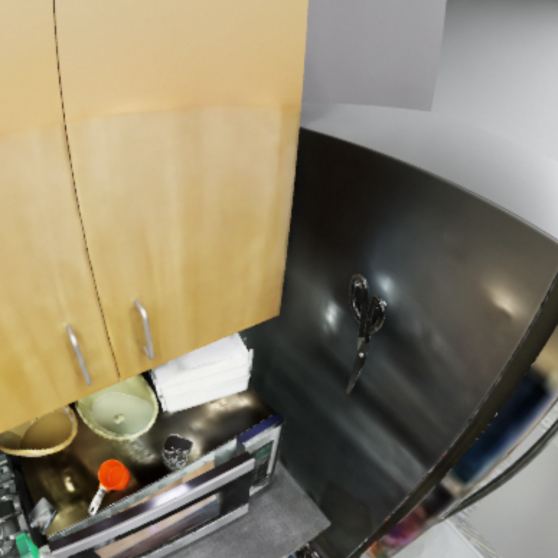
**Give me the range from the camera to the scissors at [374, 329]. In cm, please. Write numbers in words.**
fifty-four centimetres

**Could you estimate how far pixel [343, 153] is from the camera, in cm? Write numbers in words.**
fifty-two centimetres

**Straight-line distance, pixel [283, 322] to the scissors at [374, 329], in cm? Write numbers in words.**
twenty-eight centimetres

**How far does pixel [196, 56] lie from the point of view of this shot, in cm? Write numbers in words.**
forty-one centimetres

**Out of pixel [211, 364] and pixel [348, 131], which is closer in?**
pixel [348, 131]

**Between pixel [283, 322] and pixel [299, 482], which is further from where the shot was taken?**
pixel [299, 482]

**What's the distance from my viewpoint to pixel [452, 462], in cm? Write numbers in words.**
forty-nine centimetres

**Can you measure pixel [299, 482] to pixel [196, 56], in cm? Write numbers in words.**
one hundred two centimetres

